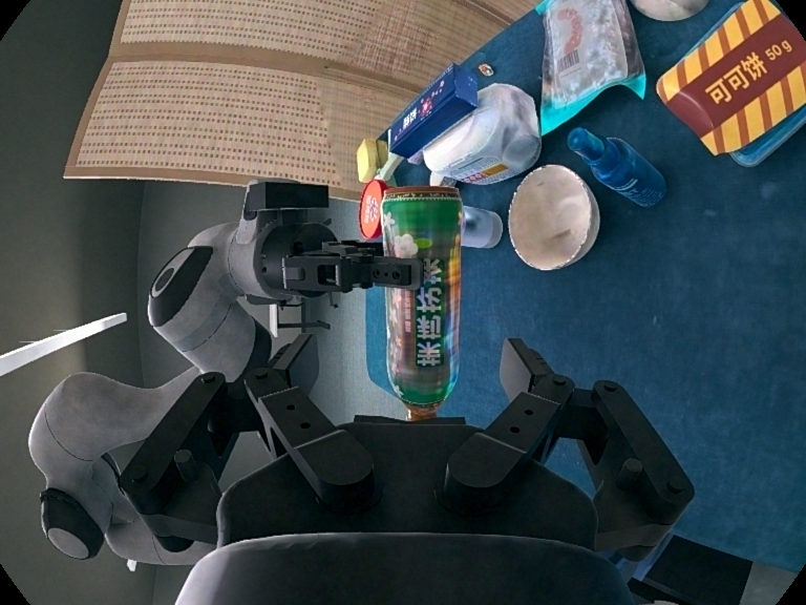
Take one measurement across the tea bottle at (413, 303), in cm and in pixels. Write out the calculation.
Physical span ≈ 5.9 cm
Edge pixels: (386, 303), (459, 303)
Span in the image = 459 − 386 = 73 px
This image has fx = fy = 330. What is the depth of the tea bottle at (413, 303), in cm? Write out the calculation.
Depth = focal length × physical span ÷ span in the image = 330 × 5.9 ÷ 73 = 26.7 cm
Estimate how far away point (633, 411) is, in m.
0.081
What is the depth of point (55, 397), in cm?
23.1
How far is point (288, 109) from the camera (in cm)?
85.7
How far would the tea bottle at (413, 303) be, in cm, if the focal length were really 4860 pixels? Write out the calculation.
Depth = focal length × physical span ÷ span in the image = 4860 × 5.9 ÷ 73 = 392.8 cm
